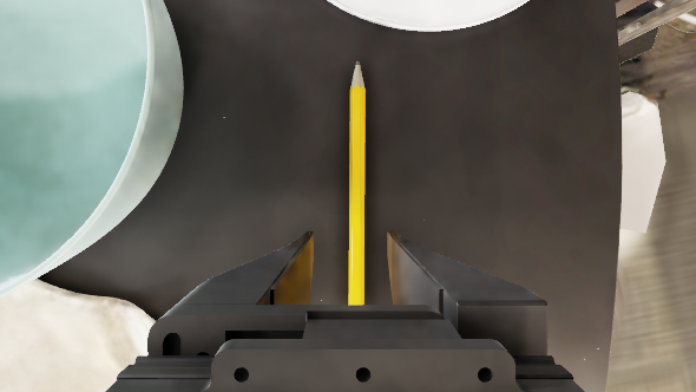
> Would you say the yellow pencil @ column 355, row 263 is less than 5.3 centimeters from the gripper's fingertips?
Yes
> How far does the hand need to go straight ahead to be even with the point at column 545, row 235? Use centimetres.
~2.8 centimeters
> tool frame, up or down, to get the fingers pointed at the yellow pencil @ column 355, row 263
Down
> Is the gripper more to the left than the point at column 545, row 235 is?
Yes
